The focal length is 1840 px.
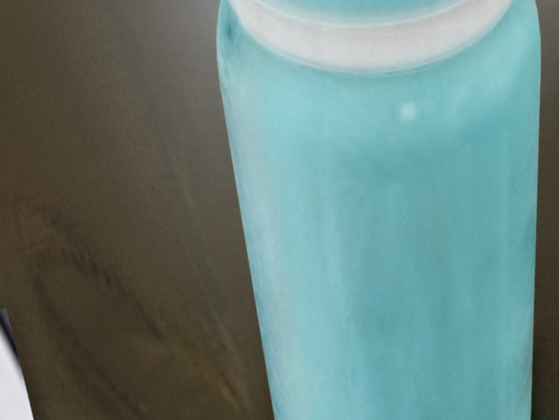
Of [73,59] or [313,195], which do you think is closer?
[313,195]

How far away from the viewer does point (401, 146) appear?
1.204 feet

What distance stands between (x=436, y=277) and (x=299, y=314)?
0.04 m

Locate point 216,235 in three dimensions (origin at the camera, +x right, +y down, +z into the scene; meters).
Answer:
(-0.019, 0.008, 0.551)

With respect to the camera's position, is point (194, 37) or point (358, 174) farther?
point (194, 37)

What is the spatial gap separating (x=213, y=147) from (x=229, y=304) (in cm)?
6.1

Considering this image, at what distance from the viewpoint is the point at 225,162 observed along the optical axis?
56.9 cm

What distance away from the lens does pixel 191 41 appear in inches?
23.77

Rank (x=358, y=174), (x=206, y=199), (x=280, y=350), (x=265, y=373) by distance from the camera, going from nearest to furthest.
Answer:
(x=358, y=174), (x=280, y=350), (x=265, y=373), (x=206, y=199)

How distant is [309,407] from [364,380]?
0.03 m

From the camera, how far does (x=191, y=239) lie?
21.69 inches

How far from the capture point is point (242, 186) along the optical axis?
0.41m

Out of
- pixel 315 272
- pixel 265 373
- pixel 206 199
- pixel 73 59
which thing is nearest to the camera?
pixel 315 272

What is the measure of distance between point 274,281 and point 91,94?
0.622 feet

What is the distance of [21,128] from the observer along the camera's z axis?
586 millimetres

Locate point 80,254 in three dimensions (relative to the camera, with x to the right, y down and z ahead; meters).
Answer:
(-0.059, 0.013, 0.551)

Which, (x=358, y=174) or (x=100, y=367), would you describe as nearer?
(x=358, y=174)

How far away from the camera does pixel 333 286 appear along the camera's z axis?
40.6cm

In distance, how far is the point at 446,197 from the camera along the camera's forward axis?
0.38 meters

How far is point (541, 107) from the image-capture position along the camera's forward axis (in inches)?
22.53

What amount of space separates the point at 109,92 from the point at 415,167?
0.24 m

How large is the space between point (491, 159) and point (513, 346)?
0.252 ft

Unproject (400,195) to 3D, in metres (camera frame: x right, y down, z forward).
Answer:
(0.025, -0.003, 0.378)
